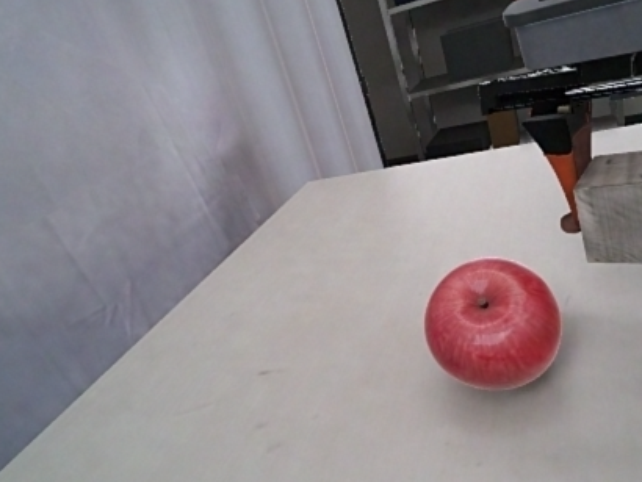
[request] How far from the camera would you say the surface at [25, 83] is?
[reply] roughly 53.5 cm
[request] Distance of the plain wooden cube at [630, 215] from camera < 10 cm?
[reply] no
[request] Tell me the distance between the camera and the surface at [415, 337].
[reply] roughly 37.8 cm
[request] Measure how far the red toy apple at [494, 310] and the plain wooden cube at [630, 215] are from each other.
[reply] roughly 8.8 cm
[request] how much behind the red toy apple at [494, 310] is the surface at [417, 385]
[reply] roughly 6.1 cm
[request] Find out if the surface at [127, 58] is farther than 200 cm from the camera
[reply] no
[request] In terms of distance to the camera, which is greater: the surface at [263, 72] or the surface at [173, 132]?
[reply] the surface at [263, 72]
[request] camera to the surface at [362, 221] distance pls
[reply] roughly 62.2 cm
